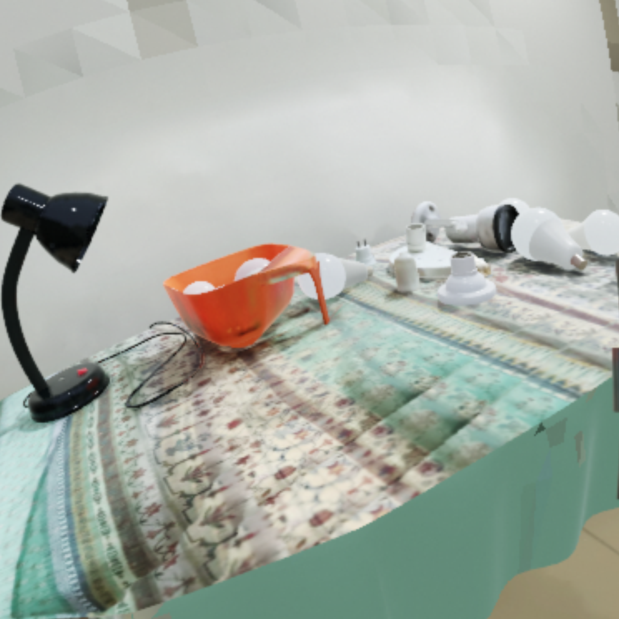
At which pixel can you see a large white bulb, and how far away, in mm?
(536,237), 835 mm

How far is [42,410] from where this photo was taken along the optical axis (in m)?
0.72

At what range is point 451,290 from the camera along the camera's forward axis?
76.8 cm

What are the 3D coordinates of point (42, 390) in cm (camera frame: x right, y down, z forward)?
(-45.8, 11.8, 76.7)

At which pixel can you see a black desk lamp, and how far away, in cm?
[77,385], 74.1 cm

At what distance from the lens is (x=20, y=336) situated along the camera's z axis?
73.8 cm

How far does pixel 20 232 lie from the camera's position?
27.22 inches

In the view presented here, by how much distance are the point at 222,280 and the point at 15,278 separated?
0.37 meters

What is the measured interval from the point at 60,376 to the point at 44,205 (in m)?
0.30

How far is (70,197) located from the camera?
690mm

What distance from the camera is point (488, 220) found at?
3.113 ft

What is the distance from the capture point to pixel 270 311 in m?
0.77

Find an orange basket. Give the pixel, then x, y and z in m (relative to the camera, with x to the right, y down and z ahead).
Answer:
(242,318), at (-0.098, 0.012, 0.725)

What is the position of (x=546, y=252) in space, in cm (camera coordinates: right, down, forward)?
(41.8, -11.8, 82.7)

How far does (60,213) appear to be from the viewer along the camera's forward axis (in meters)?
0.67
